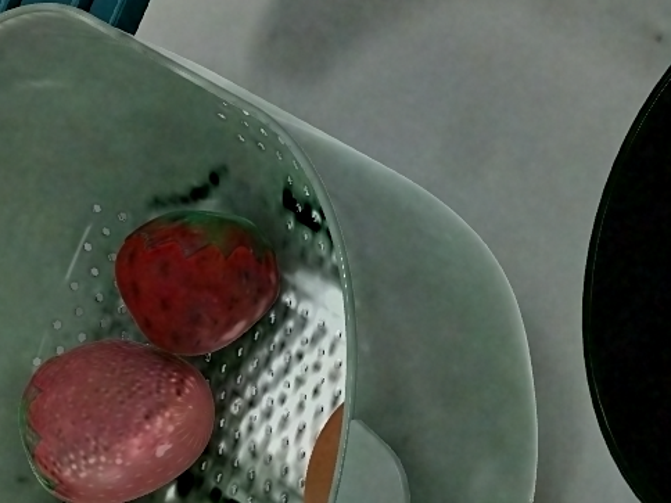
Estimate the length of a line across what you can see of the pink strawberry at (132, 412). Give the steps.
True size ≈ 5.7 cm
Edges: (25, 453), (207, 384)
Size in the image = √((207 - 25)² + (453 - 384)²) = 195 px
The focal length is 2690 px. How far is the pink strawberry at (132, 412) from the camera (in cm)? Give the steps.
Distance = focal length × true size / size in the image = 2690 × 5.7 / 195 = 78.6 cm
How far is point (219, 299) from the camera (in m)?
0.759
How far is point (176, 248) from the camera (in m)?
0.763
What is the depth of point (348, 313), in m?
0.603
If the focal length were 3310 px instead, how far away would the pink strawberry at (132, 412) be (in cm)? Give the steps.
Distance = focal length × true size / size in the image = 3310 × 5.7 / 195 = 96.8 cm
